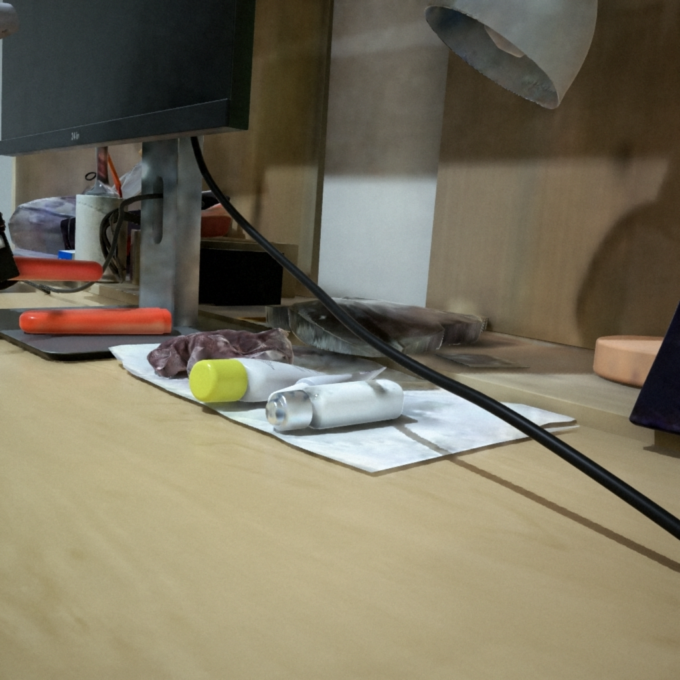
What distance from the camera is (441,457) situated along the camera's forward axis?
14.16 inches

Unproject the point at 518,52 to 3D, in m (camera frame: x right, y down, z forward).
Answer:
(0.131, -0.211, 0.539)

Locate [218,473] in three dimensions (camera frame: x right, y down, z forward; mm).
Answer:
(-52, 58, 318)

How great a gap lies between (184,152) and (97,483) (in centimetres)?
42.7

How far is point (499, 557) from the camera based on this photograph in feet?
0.828

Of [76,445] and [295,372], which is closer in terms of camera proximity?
[76,445]

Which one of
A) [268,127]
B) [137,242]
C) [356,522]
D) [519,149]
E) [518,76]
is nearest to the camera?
[356,522]

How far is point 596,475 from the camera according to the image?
260 millimetres

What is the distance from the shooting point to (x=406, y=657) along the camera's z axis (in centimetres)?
19.0

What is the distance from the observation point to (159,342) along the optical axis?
0.591 metres

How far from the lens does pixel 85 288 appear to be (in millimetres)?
824

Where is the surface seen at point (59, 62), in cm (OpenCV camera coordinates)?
(-25.4, -25.2, 66.6)

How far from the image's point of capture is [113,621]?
19.8 cm

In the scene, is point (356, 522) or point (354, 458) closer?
point (356, 522)

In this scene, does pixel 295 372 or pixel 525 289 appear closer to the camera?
pixel 295 372

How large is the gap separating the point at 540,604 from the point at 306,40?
90.9 cm

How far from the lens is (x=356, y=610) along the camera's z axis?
0.212 m

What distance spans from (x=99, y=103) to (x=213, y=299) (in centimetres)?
27.4

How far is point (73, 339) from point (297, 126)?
0.538 meters

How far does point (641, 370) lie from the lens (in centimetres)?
49.8

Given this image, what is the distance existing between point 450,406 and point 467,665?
27.6 cm

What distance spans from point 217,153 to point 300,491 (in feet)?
3.104

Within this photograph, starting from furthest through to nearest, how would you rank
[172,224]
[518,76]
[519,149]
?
[519,149]
[172,224]
[518,76]
